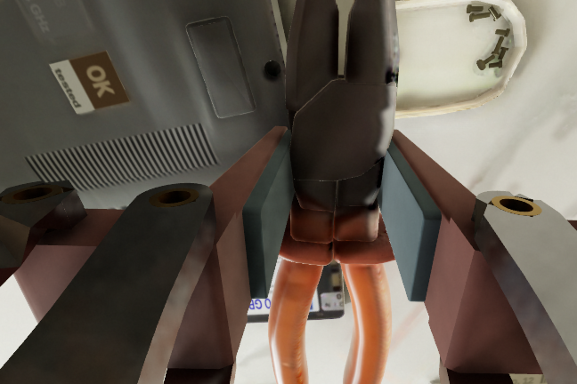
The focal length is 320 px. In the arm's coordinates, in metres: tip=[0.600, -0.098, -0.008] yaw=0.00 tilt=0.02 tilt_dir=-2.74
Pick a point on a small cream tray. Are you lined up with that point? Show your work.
Small cream tray: pixel (429, 83)
Spot straight below the gripper: (336, 131)
Error right in the picture ≈ 0.038 m
Error up in the picture ≈ 0.022 m
Picture right, in the arm's axes = (cos(yaw), sin(yaw)) = (cos(0.00), sin(0.00)) = (1.000, 0.000)
Picture up, in the arm's axes = (-sin(yaw), cos(yaw)) = (0.000, 1.000)
Move = error right · picture right + error up · picture up = 0.038 · (1.000, 0.000) + 0.022 · (0.000, 1.000) = (0.038, 0.022) m
Target = tip + move = (0.600, -0.098) + (0.038, 0.022) = (0.638, -0.076) m
Length of the move = √(0.038² + 0.022²) = 0.044 m
Lined up (within 0.02 m)? 0.044 ≥ 0.02, so no
